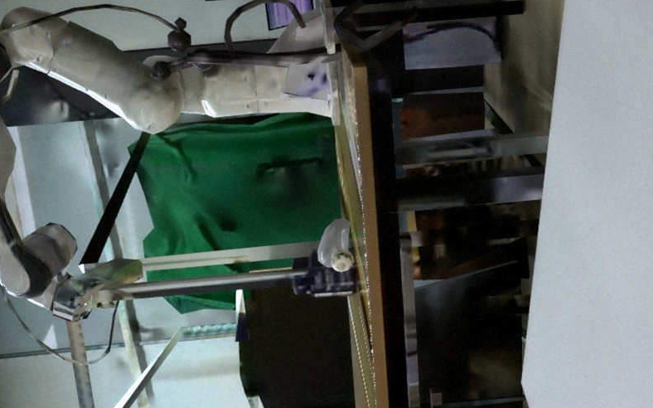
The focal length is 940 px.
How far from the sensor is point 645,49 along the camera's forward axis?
450 millimetres

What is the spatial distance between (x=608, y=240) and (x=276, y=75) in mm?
1264

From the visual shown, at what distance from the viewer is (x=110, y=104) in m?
1.734

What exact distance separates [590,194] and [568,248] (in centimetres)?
6.7

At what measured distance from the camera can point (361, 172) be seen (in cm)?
148.3

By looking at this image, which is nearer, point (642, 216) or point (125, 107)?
point (642, 216)

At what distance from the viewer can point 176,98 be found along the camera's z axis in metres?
1.715

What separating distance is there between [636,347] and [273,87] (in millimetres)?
1309

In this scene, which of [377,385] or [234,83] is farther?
[234,83]

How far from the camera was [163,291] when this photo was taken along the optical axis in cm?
194.1

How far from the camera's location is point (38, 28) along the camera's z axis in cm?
169.6

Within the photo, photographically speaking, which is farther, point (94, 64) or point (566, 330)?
point (94, 64)

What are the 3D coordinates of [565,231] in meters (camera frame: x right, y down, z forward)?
(0.159, 0.018, 0.619)

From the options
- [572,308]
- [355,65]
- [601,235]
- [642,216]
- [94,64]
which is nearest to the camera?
[642,216]

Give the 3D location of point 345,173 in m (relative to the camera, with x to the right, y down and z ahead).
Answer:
(0.041, -0.063, 1.948)

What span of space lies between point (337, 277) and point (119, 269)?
46.9cm

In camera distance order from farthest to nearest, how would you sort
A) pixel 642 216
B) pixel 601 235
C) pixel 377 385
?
pixel 377 385
pixel 601 235
pixel 642 216

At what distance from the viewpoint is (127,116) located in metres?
1.699

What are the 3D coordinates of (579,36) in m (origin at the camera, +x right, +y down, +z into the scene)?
(0.150, -0.099, 0.550)

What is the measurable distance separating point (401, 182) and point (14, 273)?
30.02 inches

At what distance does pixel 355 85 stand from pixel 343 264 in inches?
14.83

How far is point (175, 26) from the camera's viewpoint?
167.0cm

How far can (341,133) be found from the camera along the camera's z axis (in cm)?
200.7
